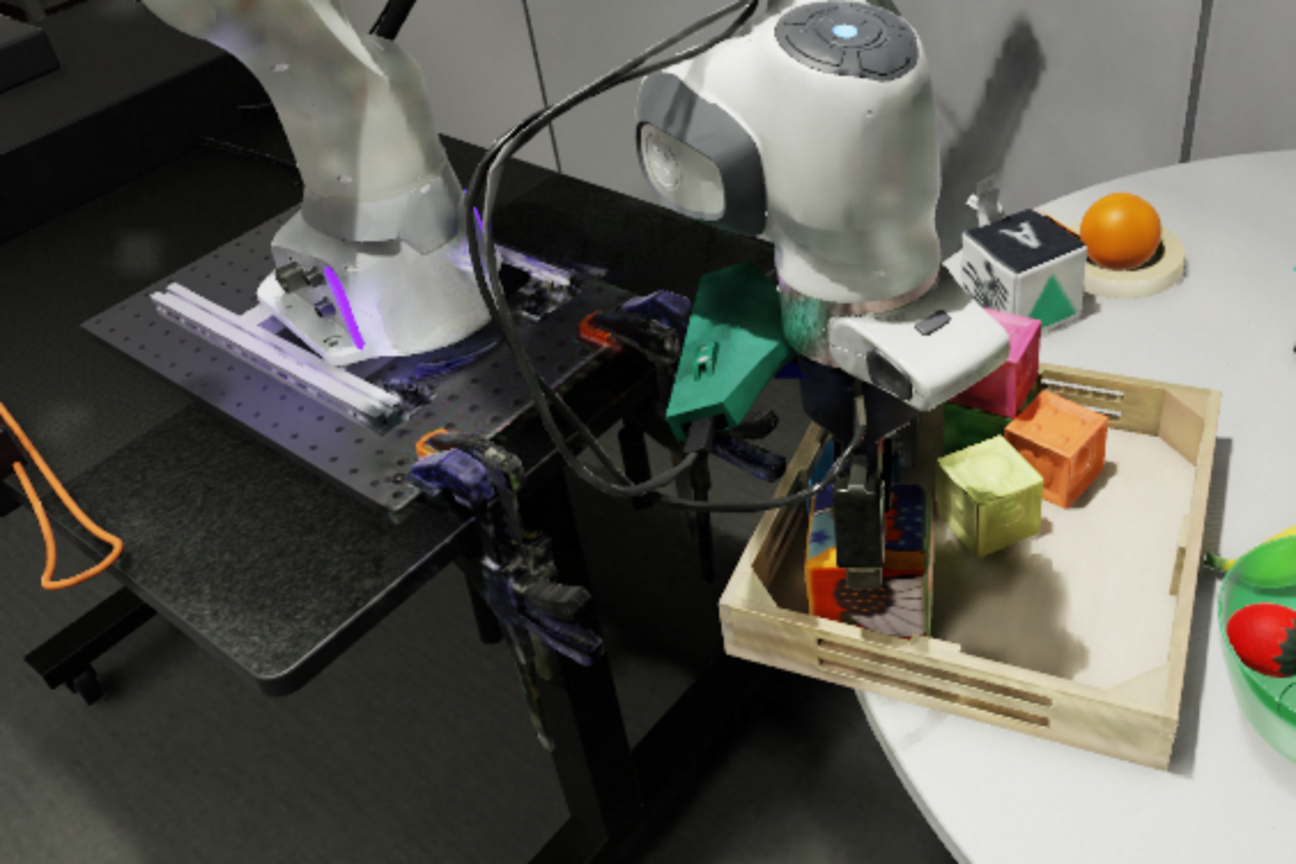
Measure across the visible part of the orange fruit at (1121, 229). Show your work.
True span: about 6.8 cm
Edge pixels: (1092, 259), (1148, 203)
Apparent span = sqrt((1148 - 1092)^2 + (259 - 203)^2) = 79 px
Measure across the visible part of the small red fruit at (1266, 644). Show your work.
True span: about 4.1 cm
Edge pixels: (1254, 670), (1286, 606)
Apparent span = sqrt((1286 - 1254)^2 + (670 - 606)^2) = 72 px
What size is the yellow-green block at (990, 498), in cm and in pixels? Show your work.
True span: about 7.3 cm
Edge pixels: (970, 446), (1009, 544)
Apparent span = sqrt((1009 - 970)^2 + (544 - 446)^2) = 105 px
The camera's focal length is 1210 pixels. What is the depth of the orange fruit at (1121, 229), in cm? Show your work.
Depth = focal length * true span / apparent span = 1210 * 6.8 / 79 = 104.2 cm
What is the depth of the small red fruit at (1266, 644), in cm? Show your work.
Depth = focal length * true span / apparent span = 1210 * 4.1 / 72 = 68.9 cm
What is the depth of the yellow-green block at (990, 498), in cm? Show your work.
Depth = focal length * true span / apparent span = 1210 * 7.3 / 105 = 84.1 cm
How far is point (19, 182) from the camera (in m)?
1.270
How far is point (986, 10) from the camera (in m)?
1.629
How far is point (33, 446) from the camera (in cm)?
99.2
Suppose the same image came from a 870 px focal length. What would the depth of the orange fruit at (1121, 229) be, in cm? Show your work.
Depth = focal length * true span / apparent span = 870 * 6.8 / 79 = 74.9 cm
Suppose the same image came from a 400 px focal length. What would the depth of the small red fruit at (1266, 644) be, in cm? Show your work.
Depth = focal length * true span / apparent span = 400 * 4.1 / 72 = 22.8 cm
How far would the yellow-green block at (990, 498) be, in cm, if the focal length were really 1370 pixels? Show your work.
Depth = focal length * true span / apparent span = 1370 * 7.3 / 105 = 95.2 cm
